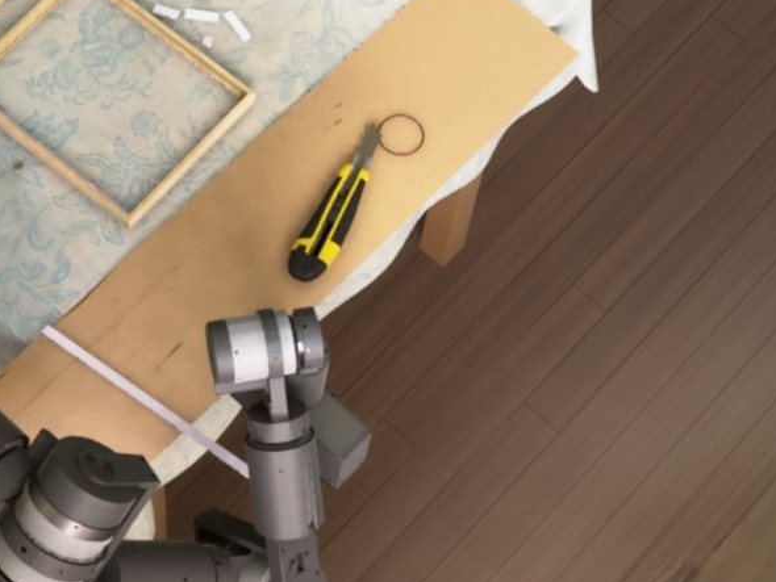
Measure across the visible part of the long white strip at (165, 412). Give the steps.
True span ≈ 26.0 cm
Opposite edges: (44, 328), (235, 462)
Span in the image = √((235 - 44)² + (462 - 328)²) = 233 px
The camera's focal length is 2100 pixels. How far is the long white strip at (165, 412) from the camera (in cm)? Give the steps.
Distance from the camera = focal length × true span / span in the image = 2100 × 26.0 / 233 = 234.3 cm
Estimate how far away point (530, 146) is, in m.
3.315
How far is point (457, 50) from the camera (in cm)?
249.3
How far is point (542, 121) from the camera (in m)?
3.335
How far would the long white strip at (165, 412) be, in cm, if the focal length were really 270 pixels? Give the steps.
Distance from the camera = focal length × true span / span in the image = 270 × 26.0 / 233 = 30.1 cm
